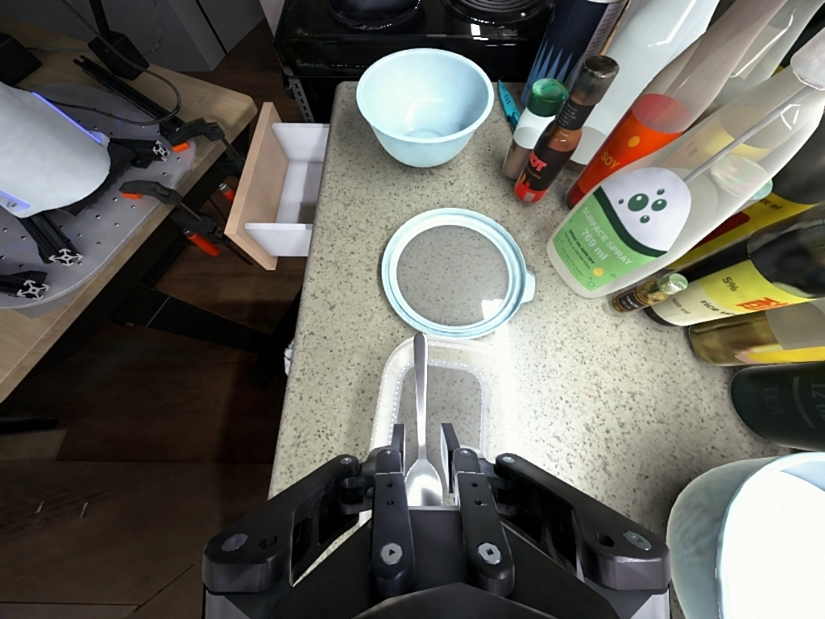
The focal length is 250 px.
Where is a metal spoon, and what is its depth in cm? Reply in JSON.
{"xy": [420, 474], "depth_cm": 25.7}
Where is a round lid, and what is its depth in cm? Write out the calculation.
Position in the image: (432, 284)
Edges: (415, 216), (492, 331)
Size in pixels = √((492 − 415)² + (331 − 216)²) = 138 px
True size ≈ 19.2 cm
Depth = focal length × true size / size in pixels = 250 × 19.2 / 138 = 34.8 cm
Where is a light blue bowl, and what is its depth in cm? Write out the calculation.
Position in the image: (697, 547)
Edges: (677, 596), (778, 456)
Size in pixels = √((778 − 677)² + (596 − 456)²) = 173 px
True size ≈ 13.3 cm
Depth = focal length × true size / size in pixels = 250 × 13.3 / 173 = 19.2 cm
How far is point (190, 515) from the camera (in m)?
0.54
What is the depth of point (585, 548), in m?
0.07
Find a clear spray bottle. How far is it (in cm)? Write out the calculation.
Position in the image: (677, 193)
Edges: (667, 144), (720, 224)
Size in pixels = √((720 − 667)² + (224 − 144)²) = 96 px
True size ≈ 7.4 cm
Depth = focal length × true size / size in pixels = 250 × 7.4 / 96 = 19.3 cm
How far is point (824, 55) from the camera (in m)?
0.13
